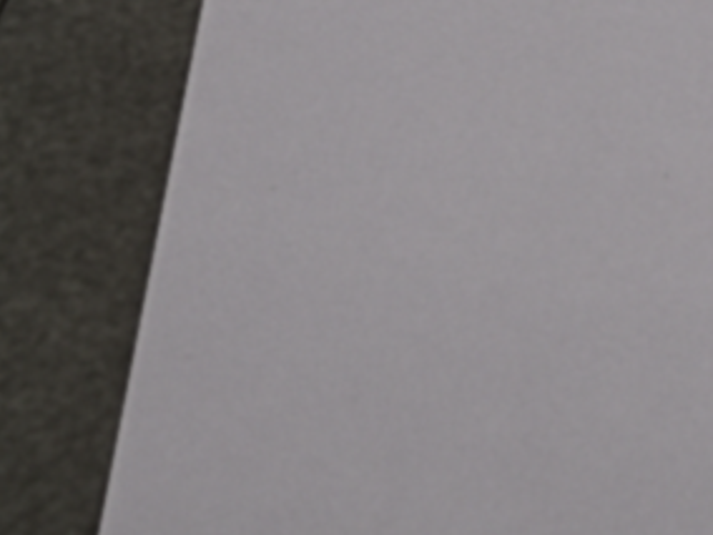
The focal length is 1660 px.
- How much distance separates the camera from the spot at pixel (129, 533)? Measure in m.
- 0.34 meters
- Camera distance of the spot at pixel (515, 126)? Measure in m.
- 0.37 meters
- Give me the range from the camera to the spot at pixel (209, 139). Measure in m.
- 0.38 meters
